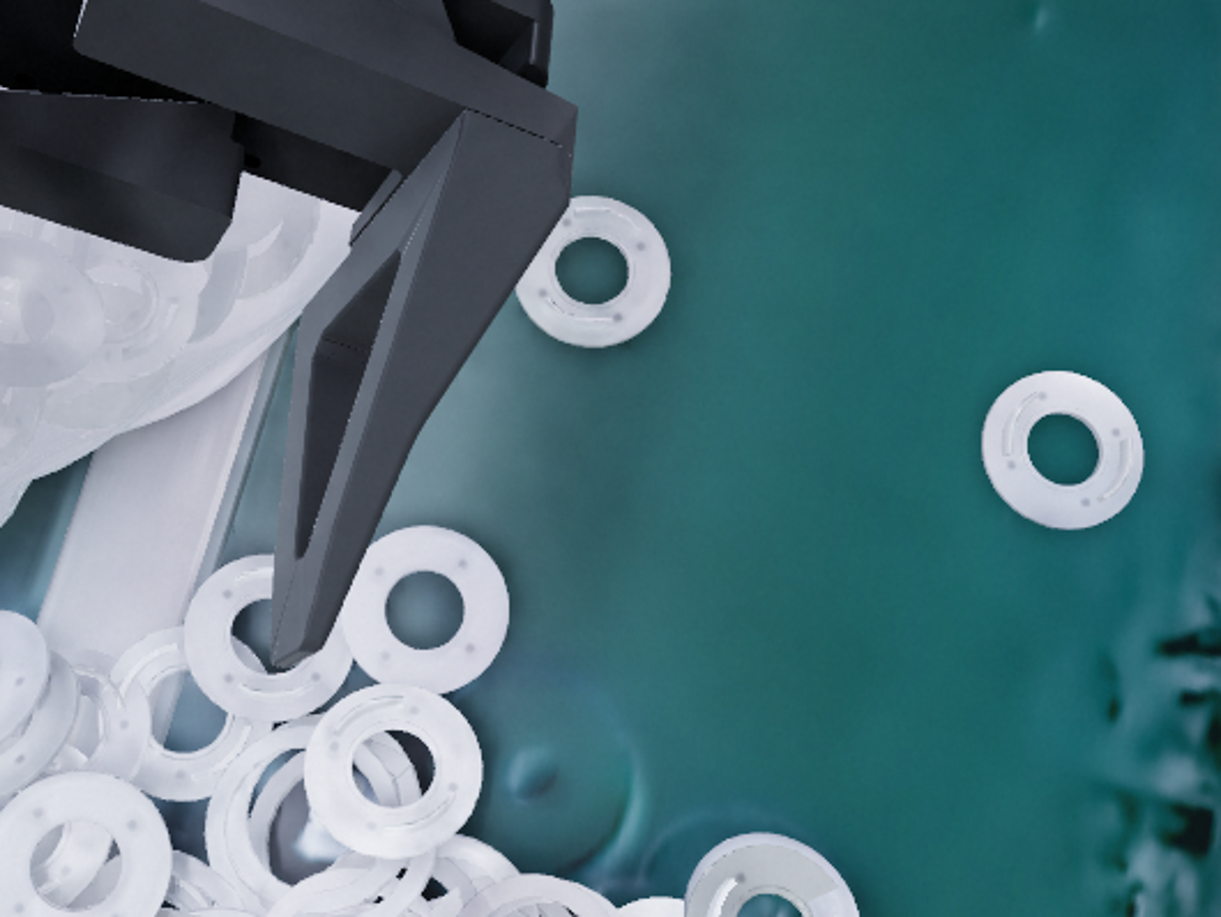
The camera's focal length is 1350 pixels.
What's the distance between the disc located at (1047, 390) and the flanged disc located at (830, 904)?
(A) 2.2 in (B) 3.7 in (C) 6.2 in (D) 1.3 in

C

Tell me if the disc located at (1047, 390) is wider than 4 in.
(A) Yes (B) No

B

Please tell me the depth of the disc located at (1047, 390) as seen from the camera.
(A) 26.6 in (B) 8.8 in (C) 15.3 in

C

